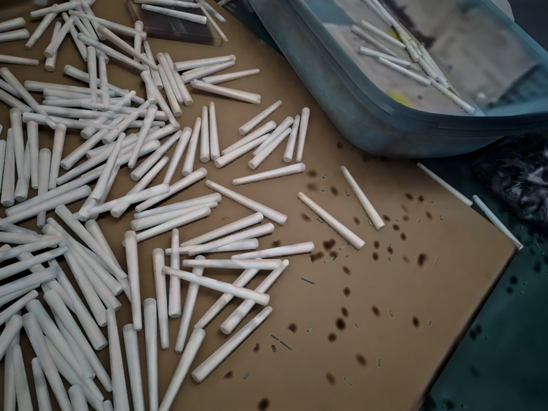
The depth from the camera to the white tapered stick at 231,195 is 11.2 inches.
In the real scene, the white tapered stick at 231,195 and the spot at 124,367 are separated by 4.5 inches, point to point.
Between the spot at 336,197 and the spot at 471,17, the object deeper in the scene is the spot at 471,17.
